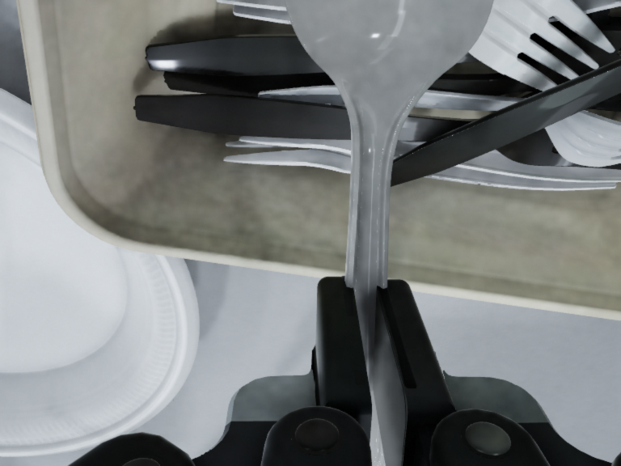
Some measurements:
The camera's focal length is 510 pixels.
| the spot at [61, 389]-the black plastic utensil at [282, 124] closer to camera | black plastic utensil at [282, 124] |
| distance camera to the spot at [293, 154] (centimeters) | 17.1 |
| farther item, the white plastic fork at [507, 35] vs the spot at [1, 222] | spot at [1, 222] |
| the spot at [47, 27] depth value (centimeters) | 12.1 |
